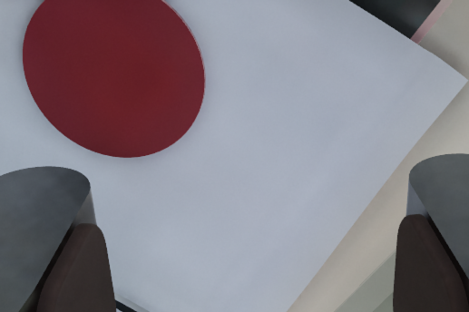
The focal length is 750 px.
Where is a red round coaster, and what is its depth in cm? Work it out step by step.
Location: (129, 47)
Opposite edges: (25, 78), (205, 78)
Size in pixels = 205 - 25 = 180 px
Actual size ~ 8.8 cm
Distance from the camera = focal length * actual size / size in pixels = 750 * 8.8 / 180 = 36.7 cm
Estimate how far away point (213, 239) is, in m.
0.393
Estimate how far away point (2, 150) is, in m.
0.385
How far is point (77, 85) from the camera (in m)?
0.358
